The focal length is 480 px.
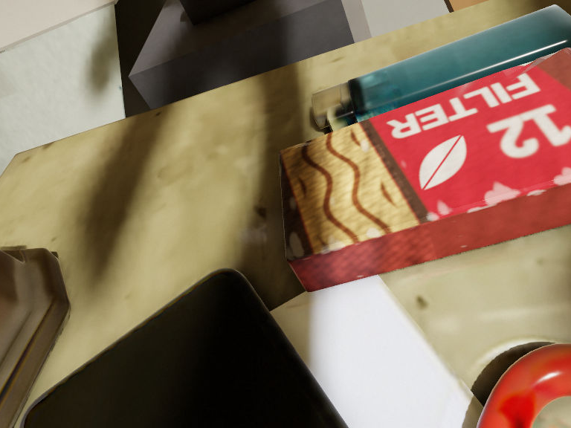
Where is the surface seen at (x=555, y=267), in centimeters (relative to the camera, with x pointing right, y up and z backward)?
(6.2, -1.2, -11.6)

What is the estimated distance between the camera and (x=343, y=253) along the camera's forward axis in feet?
0.40

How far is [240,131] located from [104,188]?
7.0 cm

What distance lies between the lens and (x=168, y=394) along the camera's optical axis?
0.12 m

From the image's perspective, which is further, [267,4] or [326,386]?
[267,4]

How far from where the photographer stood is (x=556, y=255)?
0.387 feet

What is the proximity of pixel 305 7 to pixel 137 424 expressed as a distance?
0.751ft

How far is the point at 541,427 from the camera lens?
0.10 metres

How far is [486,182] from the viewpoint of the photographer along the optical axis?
116mm

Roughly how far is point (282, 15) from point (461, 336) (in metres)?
0.22

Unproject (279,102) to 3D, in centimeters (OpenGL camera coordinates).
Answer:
(-0.3, 4.8, -20.9)

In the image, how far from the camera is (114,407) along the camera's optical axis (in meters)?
0.13

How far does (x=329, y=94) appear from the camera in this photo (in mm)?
179

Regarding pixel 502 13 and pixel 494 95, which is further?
pixel 502 13

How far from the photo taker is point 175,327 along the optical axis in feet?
0.45

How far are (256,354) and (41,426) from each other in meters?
0.07

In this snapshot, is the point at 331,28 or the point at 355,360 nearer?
the point at 355,360
